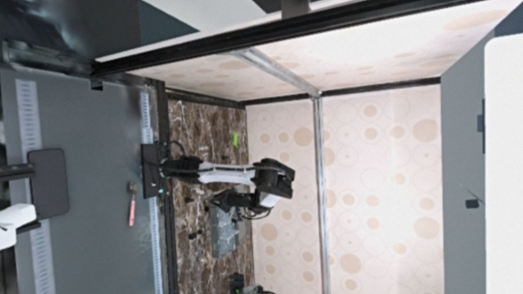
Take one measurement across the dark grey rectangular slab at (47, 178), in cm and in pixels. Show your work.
Physical size: about 15.9 cm
Edges: (44, 149), (51, 216)
Size in the image = sqrt((51 - 44)^2 + (216 - 149)^2) = 67 px
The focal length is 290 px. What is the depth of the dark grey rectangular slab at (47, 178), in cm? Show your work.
Distance from the camera = focal length * physical size / size in the image = 290 * 15.9 / 67 = 68.8 cm
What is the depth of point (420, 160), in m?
1.346
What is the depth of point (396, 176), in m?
1.395
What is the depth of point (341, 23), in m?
0.490
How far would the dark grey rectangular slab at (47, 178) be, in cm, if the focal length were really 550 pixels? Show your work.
Distance from the camera = focal length * physical size / size in the image = 550 * 15.9 / 67 = 130.5 cm
